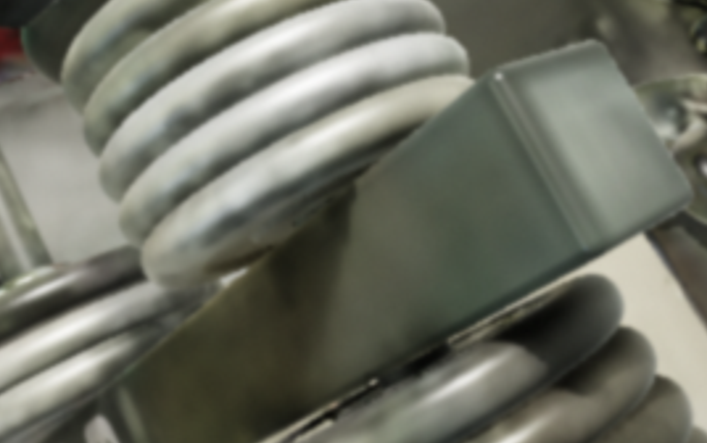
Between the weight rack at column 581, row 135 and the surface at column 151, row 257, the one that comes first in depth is the weight rack at column 581, row 135.
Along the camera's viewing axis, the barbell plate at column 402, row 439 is 9.9 inches out.
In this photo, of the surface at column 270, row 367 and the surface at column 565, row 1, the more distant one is the surface at column 565, row 1.
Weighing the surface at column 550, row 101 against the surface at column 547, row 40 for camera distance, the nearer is the surface at column 550, row 101.
